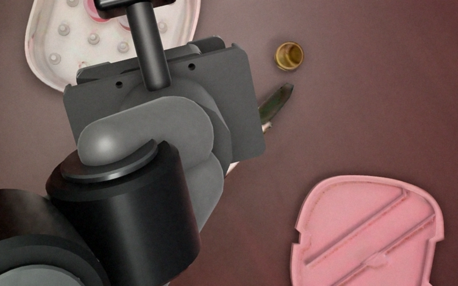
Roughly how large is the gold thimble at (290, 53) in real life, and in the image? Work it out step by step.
Real size ≈ 2.3 cm
Edge pixels: (278, 66), (299, 45)
Apparent size = √((299 − 278)² + (66 − 45)²) = 30 px
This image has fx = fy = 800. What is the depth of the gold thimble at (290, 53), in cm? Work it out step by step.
Depth = focal length × real size / apparent size = 800 × 2.3 / 30 = 61.3 cm
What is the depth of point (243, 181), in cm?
61.1
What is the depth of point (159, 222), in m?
0.323
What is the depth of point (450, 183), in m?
0.626
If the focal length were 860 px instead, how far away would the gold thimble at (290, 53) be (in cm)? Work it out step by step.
Depth = focal length × real size / apparent size = 860 × 2.3 / 30 = 65.9 cm
